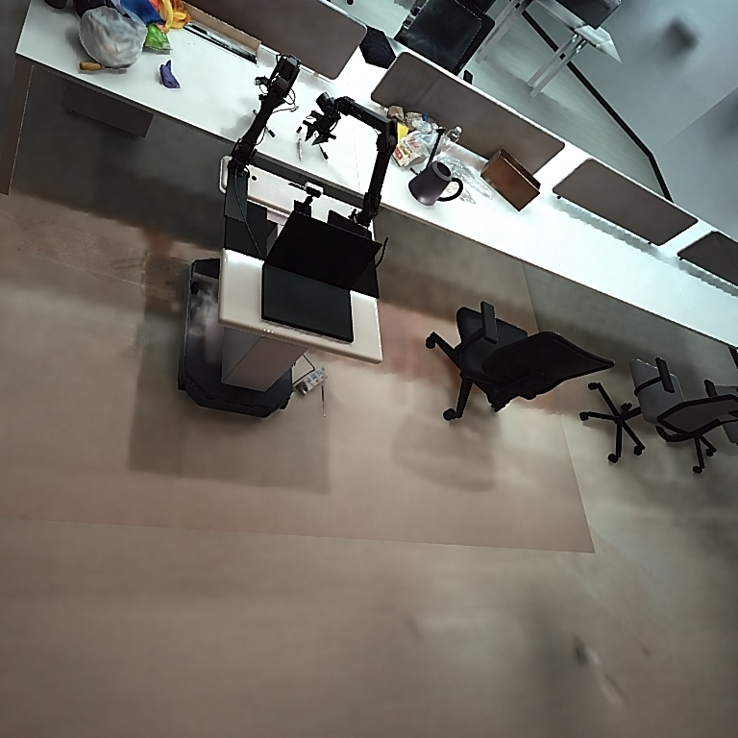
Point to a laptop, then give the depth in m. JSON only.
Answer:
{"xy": [309, 258], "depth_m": 2.284}

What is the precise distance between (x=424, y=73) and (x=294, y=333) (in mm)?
1699

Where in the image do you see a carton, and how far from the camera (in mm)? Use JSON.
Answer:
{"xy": [524, 184], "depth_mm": 3459}

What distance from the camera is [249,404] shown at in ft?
8.914

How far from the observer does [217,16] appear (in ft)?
8.953

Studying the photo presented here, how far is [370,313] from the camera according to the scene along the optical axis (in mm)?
2486

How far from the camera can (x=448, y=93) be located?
10.444 feet

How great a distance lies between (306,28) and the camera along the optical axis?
280.8 centimetres

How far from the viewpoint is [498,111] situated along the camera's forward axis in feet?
10.862

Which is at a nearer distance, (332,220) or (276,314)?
(276,314)

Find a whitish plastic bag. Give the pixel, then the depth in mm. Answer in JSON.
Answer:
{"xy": [109, 32], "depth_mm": 2179}

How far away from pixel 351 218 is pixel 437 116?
1.044 metres

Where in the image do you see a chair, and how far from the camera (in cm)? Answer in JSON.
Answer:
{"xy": [532, 371], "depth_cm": 317.8}

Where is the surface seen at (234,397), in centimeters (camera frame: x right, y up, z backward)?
(-58.9, -12.5, -267.2)

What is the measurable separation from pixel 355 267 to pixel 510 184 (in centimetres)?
156.5

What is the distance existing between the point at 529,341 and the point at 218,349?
1461 millimetres

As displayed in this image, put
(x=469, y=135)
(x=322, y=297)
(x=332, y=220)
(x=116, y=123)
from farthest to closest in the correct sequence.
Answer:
(x=469, y=135)
(x=116, y=123)
(x=332, y=220)
(x=322, y=297)

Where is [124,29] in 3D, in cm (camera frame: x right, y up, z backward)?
(-88.9, 123.5, -221.0)

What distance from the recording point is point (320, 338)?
2.275 meters

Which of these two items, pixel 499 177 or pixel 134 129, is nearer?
pixel 134 129

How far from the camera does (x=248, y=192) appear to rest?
2.407m
